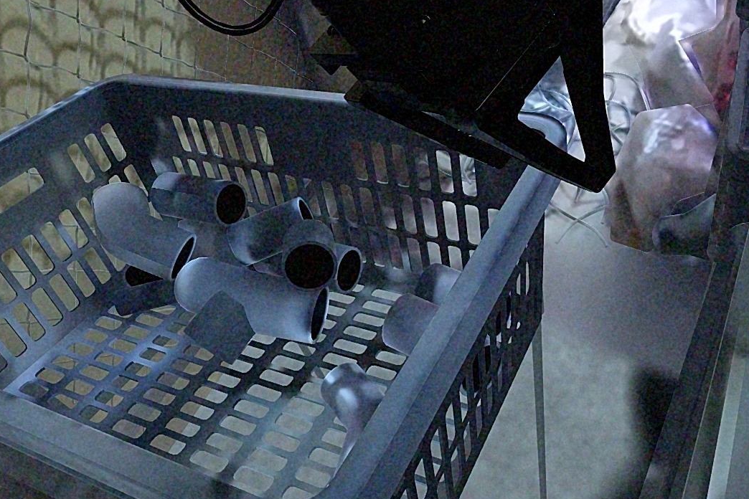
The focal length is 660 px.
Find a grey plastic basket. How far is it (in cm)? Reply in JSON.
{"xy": [90, 472], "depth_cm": 27.0}
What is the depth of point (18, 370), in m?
0.545
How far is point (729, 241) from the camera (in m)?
0.637
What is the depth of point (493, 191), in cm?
48.2
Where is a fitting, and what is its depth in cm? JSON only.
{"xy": [298, 315], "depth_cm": 50.1}
